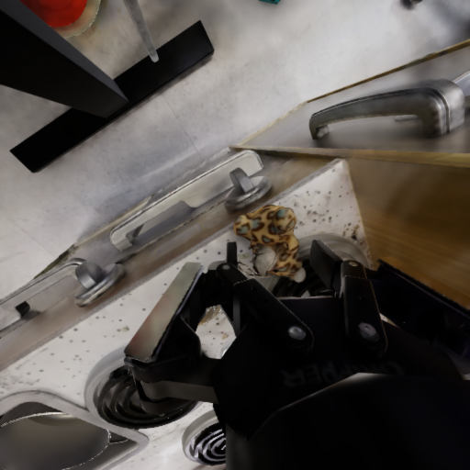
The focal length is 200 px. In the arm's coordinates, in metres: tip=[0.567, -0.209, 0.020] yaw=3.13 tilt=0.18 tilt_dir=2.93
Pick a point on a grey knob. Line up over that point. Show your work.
Grey knob: at (91, 276)
Spot straight below the gripper: (267, 241)
Offset right in the picture ≈ -0.170 m
Offset up in the picture ≈ -0.041 m
Picture right, in the arm's axes = (cos(yaw), sin(yaw)) = (cos(3.13), sin(3.13)) = (-1.000, 0.012)
Picture up, in the arm's axes = (-sin(yaw), cos(yaw)) = (-0.012, -1.000)
Move = offset right × picture right + offset up × picture up = -0.170 × (-1.000, 0.012) + (-0.041) × (-0.012, -1.000) = (0.170, 0.039) m
New position = tip + move = (0.567, -0.209) + (0.170, 0.039) = (0.737, -0.170) m
Length of the move = √(0.170² + 0.039²) = 0.174 m
Lined up already (within 0.02 m)? 0.174 ≥ 0.02, so no
